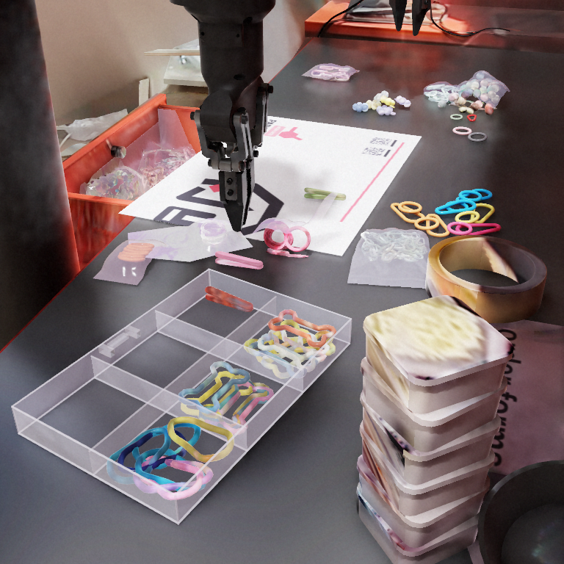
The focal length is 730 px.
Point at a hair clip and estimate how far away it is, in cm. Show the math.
Location: (229, 257)
Opposite edges: (218, 257), (262, 263)
Apparent span = √((262 − 218)² + (263 − 257)²) = 44 px
Physical span ≈ 4.1 cm
Depth = focal length × physical span ÷ apparent span = 730 × 4.1 ÷ 44 = 68.0 cm
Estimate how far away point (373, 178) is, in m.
0.824
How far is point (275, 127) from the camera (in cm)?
96.3
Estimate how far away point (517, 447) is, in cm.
46.6
